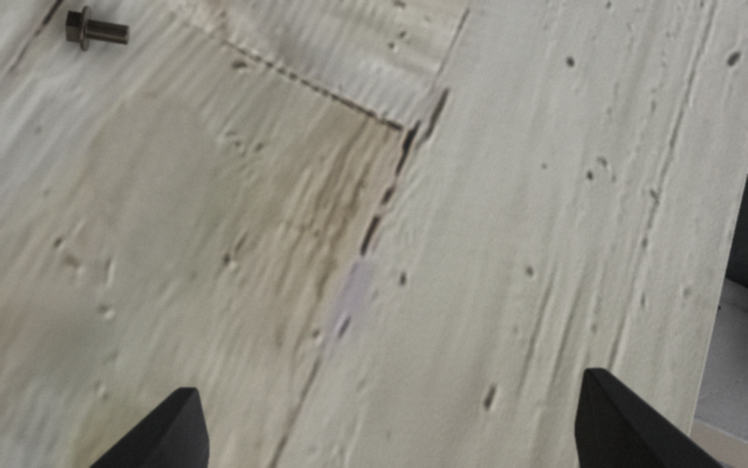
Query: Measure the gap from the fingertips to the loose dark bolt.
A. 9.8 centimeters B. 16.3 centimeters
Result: B.
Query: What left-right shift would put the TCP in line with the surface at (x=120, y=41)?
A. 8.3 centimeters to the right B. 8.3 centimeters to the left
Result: B.
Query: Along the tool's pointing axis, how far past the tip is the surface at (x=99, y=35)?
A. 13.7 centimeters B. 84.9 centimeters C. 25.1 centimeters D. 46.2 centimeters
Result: A.
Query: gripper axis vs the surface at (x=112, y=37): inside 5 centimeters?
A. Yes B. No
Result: B.
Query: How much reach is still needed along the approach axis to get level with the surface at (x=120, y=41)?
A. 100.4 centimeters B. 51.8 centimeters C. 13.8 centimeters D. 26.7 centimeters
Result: C.
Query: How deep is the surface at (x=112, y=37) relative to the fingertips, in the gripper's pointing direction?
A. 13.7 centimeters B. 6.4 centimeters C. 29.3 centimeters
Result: A.
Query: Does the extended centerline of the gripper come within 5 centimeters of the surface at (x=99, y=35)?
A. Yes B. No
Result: B.
